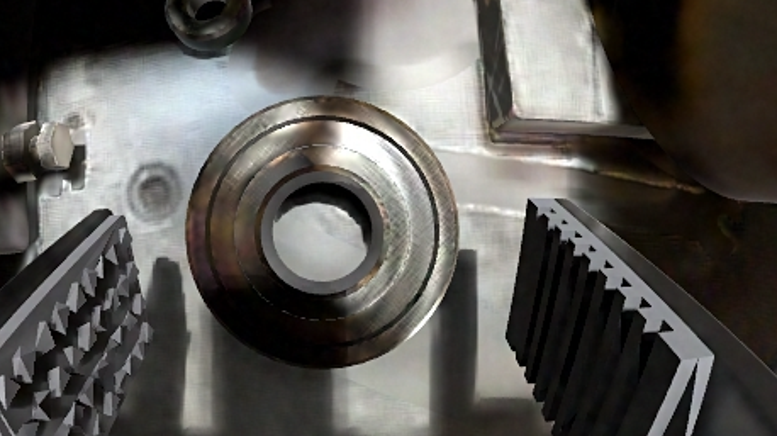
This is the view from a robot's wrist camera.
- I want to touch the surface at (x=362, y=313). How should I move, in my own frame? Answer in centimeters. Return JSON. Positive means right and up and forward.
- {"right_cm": 0.5, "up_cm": -1.5, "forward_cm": 1.3}
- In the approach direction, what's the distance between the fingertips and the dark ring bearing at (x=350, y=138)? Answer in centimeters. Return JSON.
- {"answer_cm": 2.5}
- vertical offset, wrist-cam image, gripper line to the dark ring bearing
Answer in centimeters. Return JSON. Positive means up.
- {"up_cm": 1.5}
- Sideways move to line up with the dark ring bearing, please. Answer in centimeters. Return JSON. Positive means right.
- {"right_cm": 0.3}
